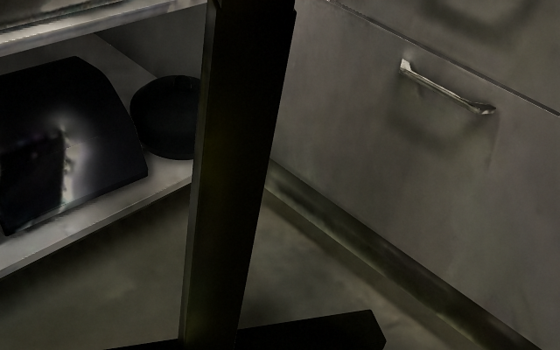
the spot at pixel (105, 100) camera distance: 43 in
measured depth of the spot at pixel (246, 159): 26 in
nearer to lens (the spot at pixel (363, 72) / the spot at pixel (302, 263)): The spot at pixel (363, 72)
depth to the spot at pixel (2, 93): 40 in
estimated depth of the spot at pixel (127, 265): 45 in
